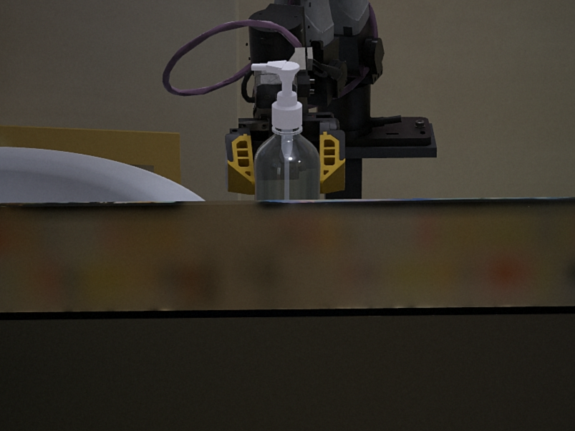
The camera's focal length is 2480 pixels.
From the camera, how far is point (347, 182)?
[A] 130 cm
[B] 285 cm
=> B
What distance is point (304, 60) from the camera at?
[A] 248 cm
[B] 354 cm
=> A
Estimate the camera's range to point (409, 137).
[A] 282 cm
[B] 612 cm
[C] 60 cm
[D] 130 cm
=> A
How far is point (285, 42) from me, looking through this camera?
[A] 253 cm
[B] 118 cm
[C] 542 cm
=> A
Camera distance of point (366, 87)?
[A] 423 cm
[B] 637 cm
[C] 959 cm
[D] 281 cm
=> D
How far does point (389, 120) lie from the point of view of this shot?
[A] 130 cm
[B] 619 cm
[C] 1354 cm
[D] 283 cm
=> D
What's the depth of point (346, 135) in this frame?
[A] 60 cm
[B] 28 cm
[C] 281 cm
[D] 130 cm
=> C
